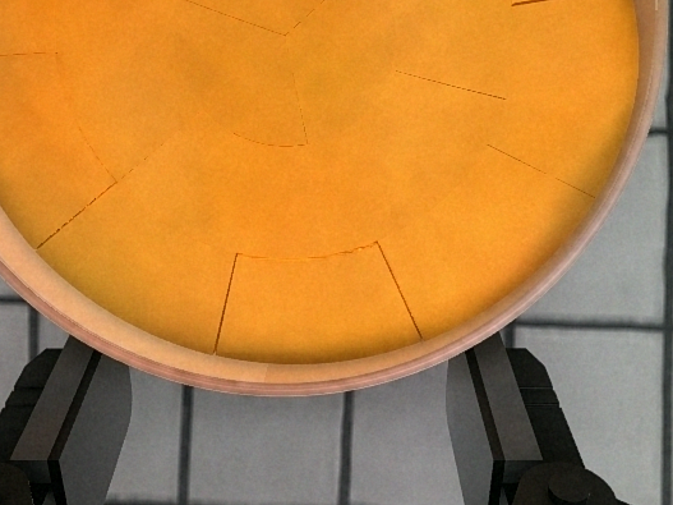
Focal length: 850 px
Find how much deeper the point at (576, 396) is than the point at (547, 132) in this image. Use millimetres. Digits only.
72
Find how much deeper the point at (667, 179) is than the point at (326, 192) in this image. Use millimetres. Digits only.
67
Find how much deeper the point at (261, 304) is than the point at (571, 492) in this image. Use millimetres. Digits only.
34
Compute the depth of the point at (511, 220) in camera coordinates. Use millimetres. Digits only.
135
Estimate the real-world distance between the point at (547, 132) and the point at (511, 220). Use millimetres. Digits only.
15
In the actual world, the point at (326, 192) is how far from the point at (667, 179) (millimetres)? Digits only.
106
